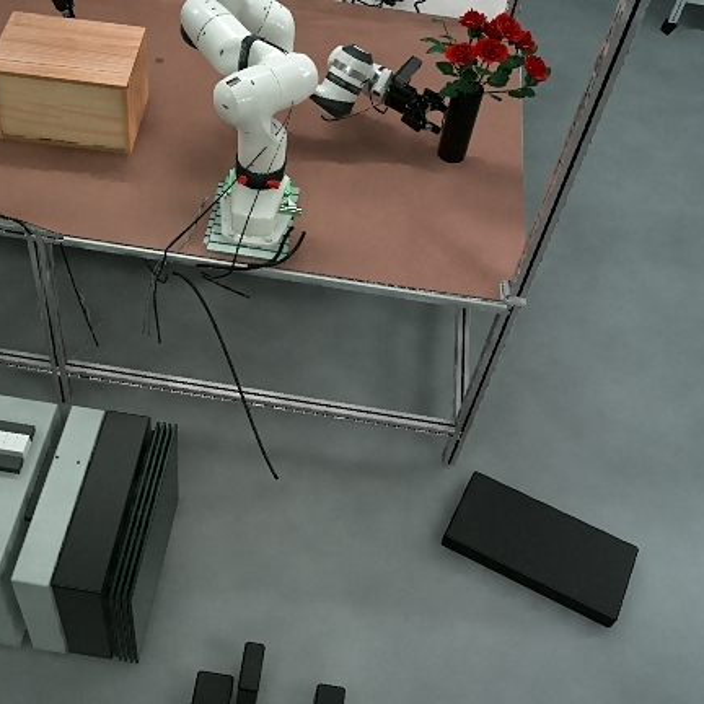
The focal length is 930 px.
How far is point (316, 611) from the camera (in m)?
2.466
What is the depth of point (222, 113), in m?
1.995
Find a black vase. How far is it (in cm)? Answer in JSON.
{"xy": [448, 142], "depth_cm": 244.7}
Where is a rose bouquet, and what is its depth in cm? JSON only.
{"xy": [491, 49], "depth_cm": 219.5}
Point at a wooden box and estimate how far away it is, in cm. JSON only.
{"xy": [48, 82], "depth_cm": 225.9}
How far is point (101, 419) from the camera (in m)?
2.317
